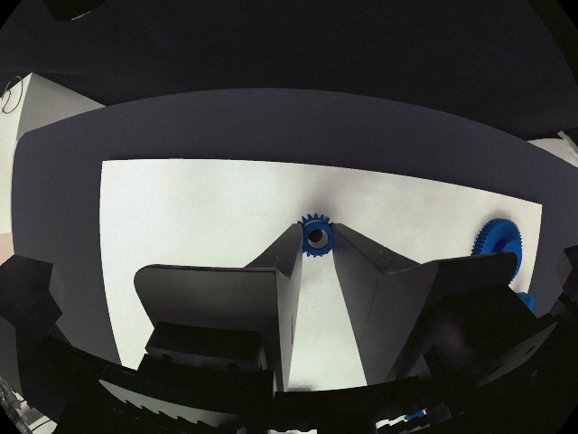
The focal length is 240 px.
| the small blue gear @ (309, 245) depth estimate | 0.106 m |
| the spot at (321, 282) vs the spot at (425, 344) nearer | the spot at (425, 344) |
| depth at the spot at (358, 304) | 0.076 m |
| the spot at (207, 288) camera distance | 0.038 m |
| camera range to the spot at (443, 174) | 0.141 m |
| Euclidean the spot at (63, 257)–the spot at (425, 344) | 0.262 m |
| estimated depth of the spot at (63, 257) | 0.147 m |
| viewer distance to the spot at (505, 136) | 0.138 m |
